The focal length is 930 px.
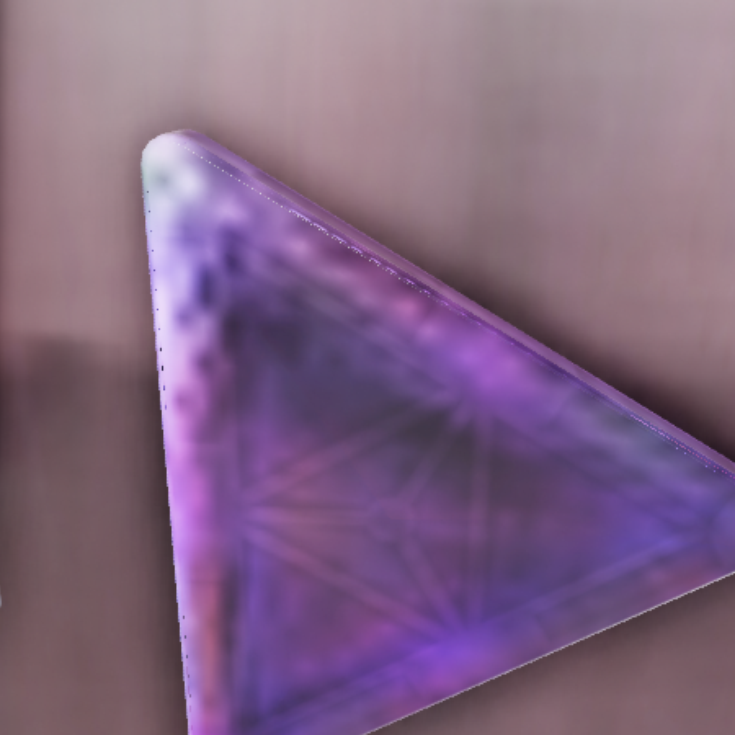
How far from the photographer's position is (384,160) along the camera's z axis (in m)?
0.087

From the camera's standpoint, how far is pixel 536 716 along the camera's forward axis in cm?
10.4

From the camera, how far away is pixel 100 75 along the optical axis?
0.087 meters

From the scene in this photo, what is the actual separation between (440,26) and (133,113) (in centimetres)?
2.9

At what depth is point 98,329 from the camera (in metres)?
0.095

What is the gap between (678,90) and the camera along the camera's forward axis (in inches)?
3.23

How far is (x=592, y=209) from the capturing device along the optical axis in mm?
86

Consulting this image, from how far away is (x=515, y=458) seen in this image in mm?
88

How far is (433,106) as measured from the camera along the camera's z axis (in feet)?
0.279

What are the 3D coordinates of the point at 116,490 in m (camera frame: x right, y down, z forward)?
(-0.025, 0.013, 0.100)

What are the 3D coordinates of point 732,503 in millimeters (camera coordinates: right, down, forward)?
(36, 13, 87)
